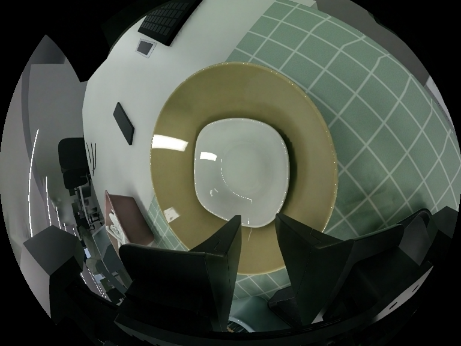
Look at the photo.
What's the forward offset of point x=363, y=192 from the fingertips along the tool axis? 0.046 m
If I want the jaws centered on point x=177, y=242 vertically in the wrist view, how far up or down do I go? Down: 0.184 m
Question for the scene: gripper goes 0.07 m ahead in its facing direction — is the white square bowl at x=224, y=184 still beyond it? Yes
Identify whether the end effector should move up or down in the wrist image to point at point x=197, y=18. Up
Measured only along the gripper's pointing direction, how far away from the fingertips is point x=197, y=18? 0.188 m
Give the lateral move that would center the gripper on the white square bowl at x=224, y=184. Left: 0.035 m
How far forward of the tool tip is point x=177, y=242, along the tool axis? 0.197 m
